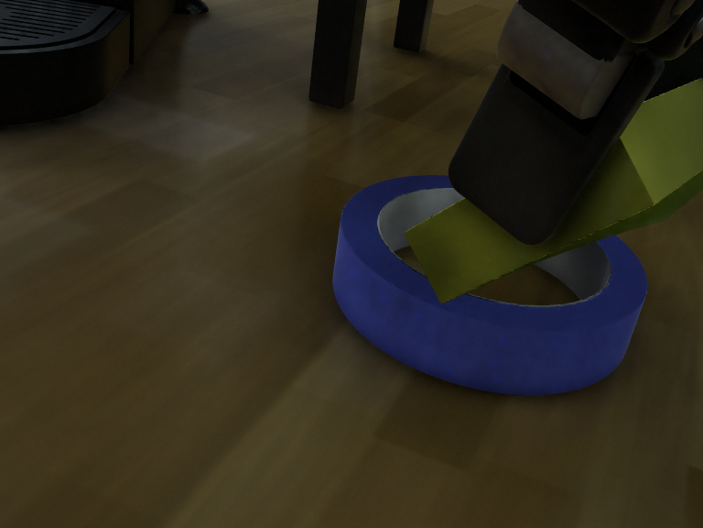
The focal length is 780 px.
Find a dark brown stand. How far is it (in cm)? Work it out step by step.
Location: (343, 33)
Edges: (313, 50), (359, 55)
Apparent size = sqrt((359 - 313)^2 + (55 - 50)^2) = 46 px
Real size: about 2.5 cm
Depth = focal length * real size / apparent size = 780 * 2.5 / 46 = 42.4 cm
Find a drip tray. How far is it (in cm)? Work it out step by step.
Location: (35, 95)
Edges: (47, 46), (68, 116)
Apparent size = sqrt((68 - 47)^2 + (116 - 46)^2) = 73 px
Real size: about 3.0 cm
Depth = focal length * real size / apparent size = 780 * 3.0 / 73 = 32.1 cm
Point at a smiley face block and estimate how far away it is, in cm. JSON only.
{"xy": [451, 260], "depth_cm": 14.9}
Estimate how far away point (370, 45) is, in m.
0.54
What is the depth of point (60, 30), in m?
0.33
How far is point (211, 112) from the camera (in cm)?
37.2
